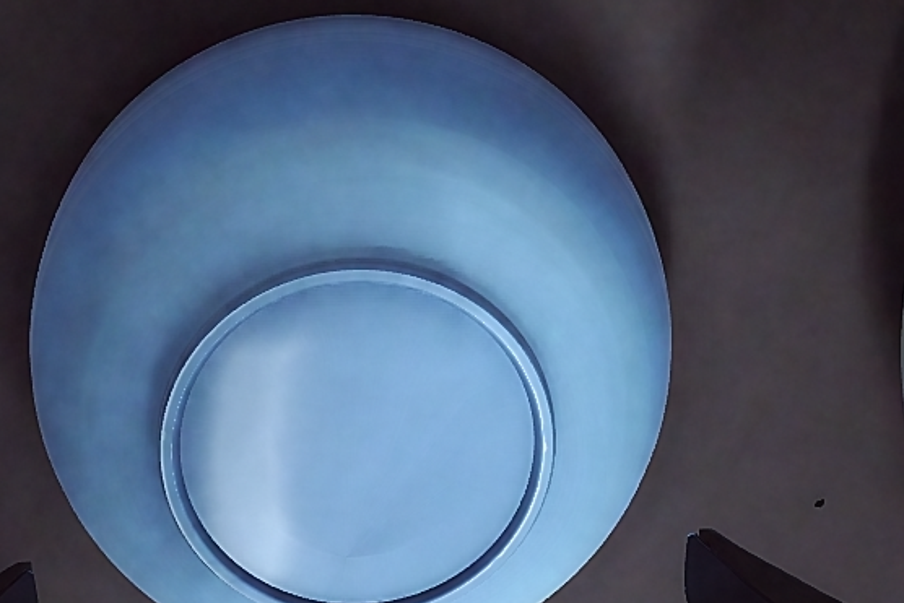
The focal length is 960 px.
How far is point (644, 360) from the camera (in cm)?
16.9
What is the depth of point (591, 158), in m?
0.174
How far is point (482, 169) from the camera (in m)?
0.156
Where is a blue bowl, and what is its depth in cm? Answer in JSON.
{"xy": [382, 321], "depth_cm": 15.0}
